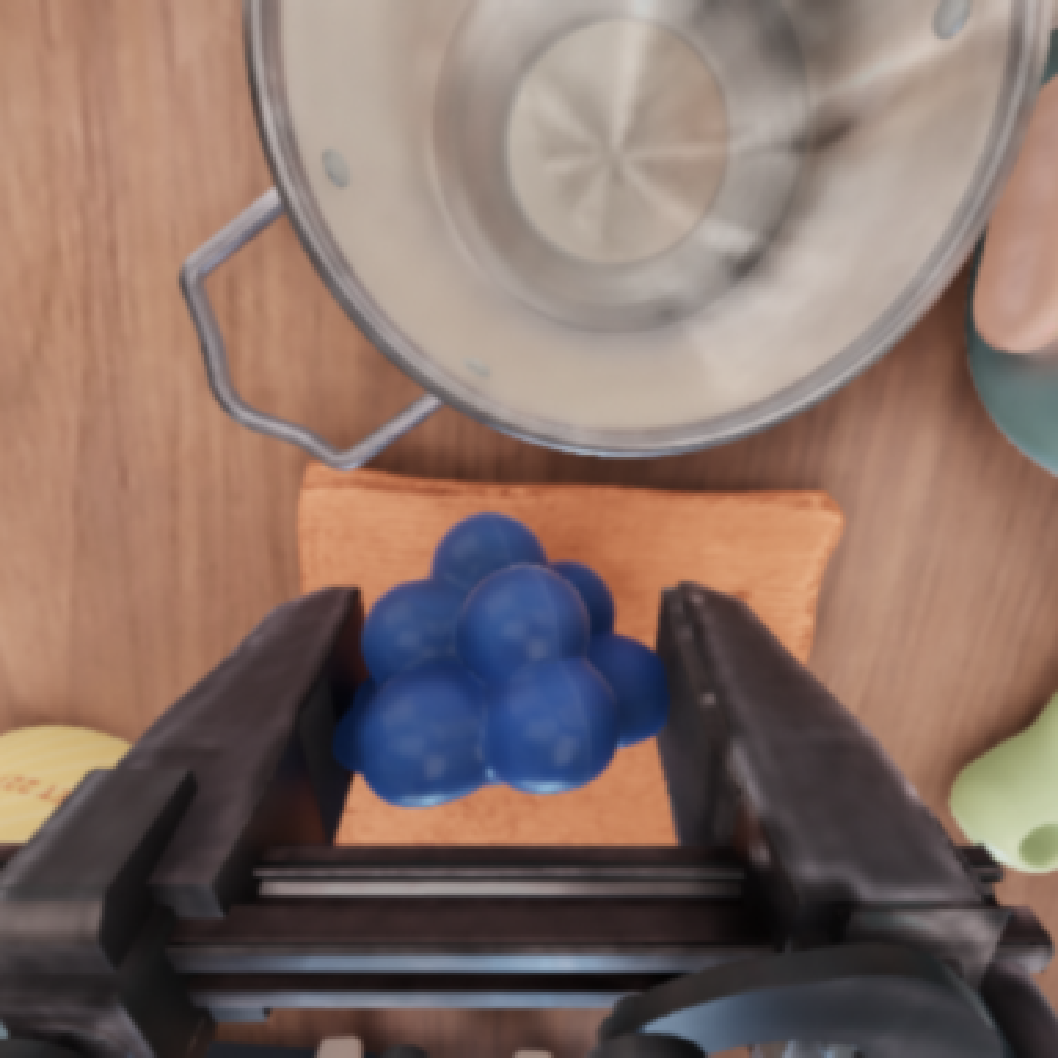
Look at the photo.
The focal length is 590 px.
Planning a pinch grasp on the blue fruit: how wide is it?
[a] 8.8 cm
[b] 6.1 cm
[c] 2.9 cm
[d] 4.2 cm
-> d
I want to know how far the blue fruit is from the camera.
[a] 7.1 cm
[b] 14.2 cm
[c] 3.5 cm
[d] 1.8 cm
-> a
